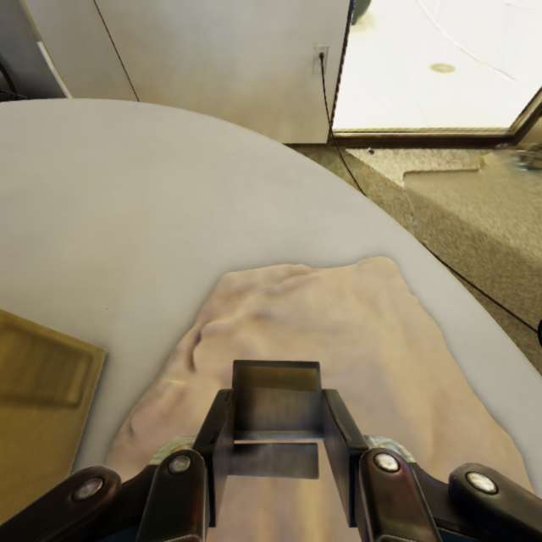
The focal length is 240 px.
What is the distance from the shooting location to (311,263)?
0.815 ft

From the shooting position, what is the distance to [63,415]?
15.9cm

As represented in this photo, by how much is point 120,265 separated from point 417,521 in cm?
28.7

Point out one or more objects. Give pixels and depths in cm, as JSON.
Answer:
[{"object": "metal bracket", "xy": [271, 392], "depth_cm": 10.6}]

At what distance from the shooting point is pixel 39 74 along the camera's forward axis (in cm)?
58.1

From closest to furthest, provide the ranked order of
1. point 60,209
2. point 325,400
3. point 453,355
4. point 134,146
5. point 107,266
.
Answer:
point 325,400 → point 453,355 → point 107,266 → point 60,209 → point 134,146

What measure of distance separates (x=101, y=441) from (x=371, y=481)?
0.202 metres

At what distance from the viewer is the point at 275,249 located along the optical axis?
260mm

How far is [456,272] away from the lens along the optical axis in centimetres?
104.0

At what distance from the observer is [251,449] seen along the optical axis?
9.6 centimetres

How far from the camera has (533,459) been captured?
6.25 inches

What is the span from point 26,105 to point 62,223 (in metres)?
0.396

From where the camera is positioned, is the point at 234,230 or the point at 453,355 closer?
the point at 453,355

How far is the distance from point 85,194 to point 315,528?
414 millimetres

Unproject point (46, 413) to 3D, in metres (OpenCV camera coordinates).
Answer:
(-0.138, 0.088, 0.148)

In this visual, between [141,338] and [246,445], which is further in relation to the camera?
[141,338]

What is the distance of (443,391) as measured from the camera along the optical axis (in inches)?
6.99

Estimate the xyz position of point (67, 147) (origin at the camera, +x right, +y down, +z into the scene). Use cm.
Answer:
(-32.7, -19.8, 38.5)
